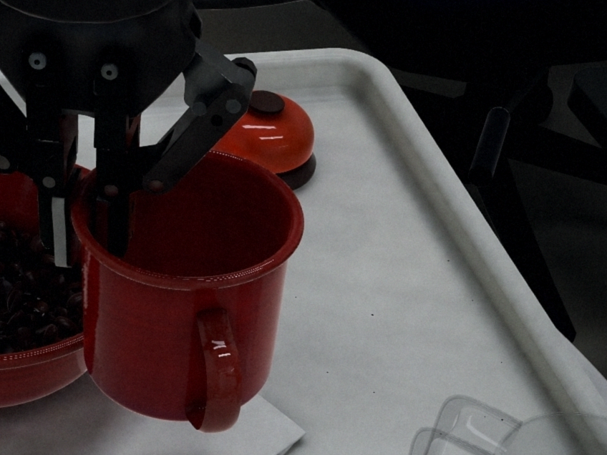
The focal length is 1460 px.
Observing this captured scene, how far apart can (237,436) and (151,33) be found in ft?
0.77

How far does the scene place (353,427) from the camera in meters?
0.70

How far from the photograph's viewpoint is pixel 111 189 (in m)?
0.56

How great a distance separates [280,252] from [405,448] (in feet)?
0.58

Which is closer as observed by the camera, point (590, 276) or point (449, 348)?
point (449, 348)

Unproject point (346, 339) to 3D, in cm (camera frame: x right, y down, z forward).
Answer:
(2.2, 5.8, 74.8)

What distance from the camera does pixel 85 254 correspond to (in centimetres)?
56.3

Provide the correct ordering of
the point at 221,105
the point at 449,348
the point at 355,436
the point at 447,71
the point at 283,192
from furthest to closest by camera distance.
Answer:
the point at 447,71, the point at 449,348, the point at 355,436, the point at 283,192, the point at 221,105

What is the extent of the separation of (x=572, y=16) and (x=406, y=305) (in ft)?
3.09

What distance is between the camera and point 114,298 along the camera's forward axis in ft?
1.82

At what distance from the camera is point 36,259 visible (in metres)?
0.73

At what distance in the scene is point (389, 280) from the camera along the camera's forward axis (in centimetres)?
79.1

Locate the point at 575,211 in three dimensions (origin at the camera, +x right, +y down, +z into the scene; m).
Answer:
(0.404, -0.024, 2.161)

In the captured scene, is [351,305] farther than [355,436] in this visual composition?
Yes

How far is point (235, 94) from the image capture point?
0.52 m

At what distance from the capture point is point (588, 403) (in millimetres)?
695

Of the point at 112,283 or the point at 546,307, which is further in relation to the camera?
the point at 546,307

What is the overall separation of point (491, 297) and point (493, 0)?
91.0 cm

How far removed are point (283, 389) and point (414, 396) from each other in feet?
0.21

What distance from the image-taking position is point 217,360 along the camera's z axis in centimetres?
53.7

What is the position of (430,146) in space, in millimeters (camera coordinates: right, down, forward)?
(75, -48, 858)

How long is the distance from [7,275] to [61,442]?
105mm

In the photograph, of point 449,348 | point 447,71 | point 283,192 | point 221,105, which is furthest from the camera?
point 447,71
